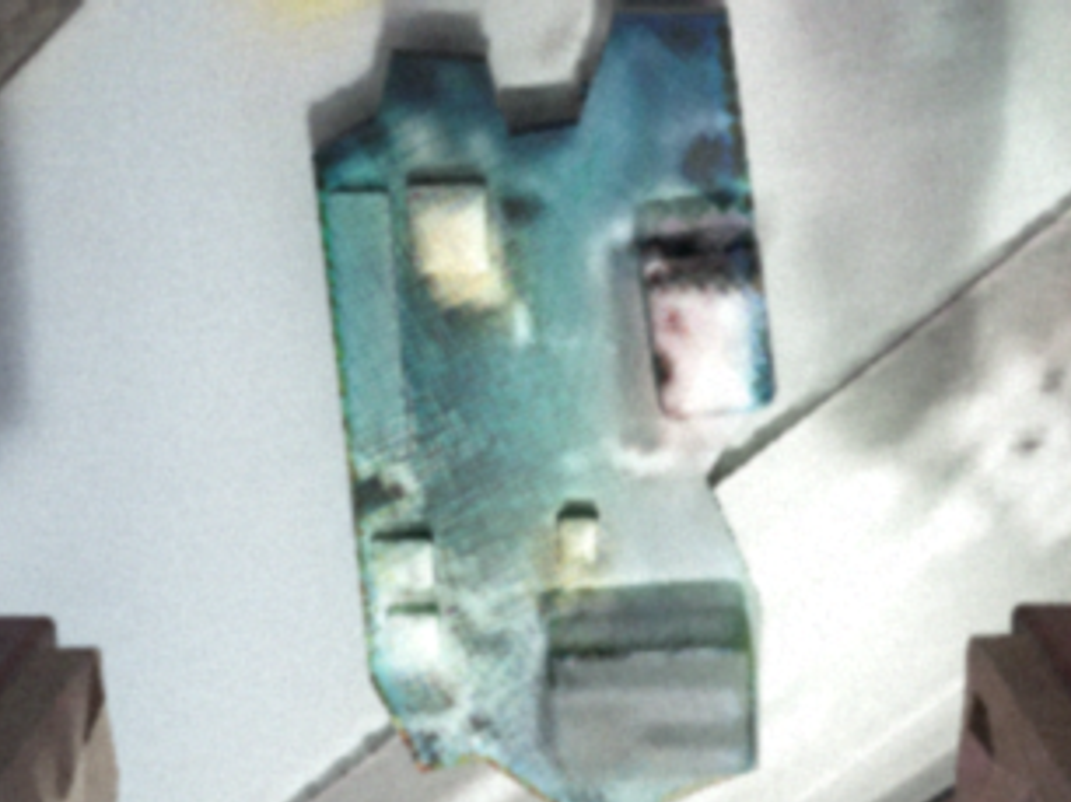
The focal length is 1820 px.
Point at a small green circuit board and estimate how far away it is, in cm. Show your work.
Pixel: (488, 292)
Edge pixels: (350, 488), (723, 446)
Size in the image = √((723 - 350)² + (488 - 446)²) = 375 px
Real size ≈ 1.7 cm
Depth = focal length × real size / size in the image = 1820 × 1.7 / 375 = 8.3 cm
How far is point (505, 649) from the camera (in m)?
0.091
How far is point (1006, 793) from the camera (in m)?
0.063
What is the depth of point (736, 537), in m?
0.088
